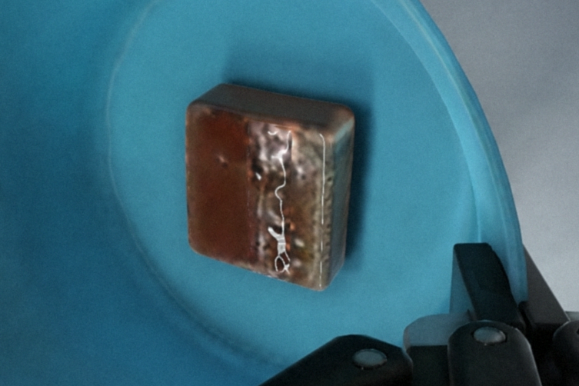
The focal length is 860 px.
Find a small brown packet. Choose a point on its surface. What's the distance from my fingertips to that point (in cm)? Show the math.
Where the fingertips would meet: at (484, 287), depth ≈ 17.4 cm
Small brown packet: at (271, 196), depth ≈ 21.8 cm
Forward = object depth - fingertip depth = 21.8 - 17.4 = 4.4 cm
Right of the fingertips ≈ -4.6 cm
Down from the fingertips ≈ -2.2 cm
Total distance = √(forward² + right² + down²) = √(4.4² + (-4.6)² + (-2.2)²) = 6.7 cm
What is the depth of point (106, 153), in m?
0.263
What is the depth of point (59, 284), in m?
0.255
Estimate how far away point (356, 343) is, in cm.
12.6
